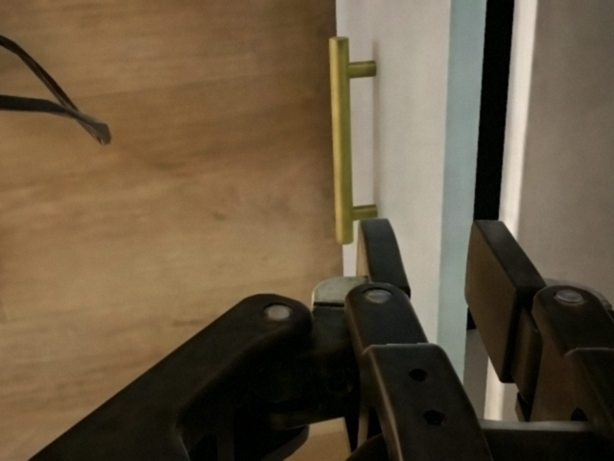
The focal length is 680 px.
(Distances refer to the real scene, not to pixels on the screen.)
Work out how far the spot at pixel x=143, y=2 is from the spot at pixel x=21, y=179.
214 millimeters
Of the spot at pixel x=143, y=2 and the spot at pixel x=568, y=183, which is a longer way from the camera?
The spot at pixel x=143, y=2
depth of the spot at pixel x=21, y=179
672 millimeters
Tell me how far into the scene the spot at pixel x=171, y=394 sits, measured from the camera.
95 millimeters
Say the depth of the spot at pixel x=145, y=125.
668 millimeters
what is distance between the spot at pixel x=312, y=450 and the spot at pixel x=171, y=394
819 millimeters
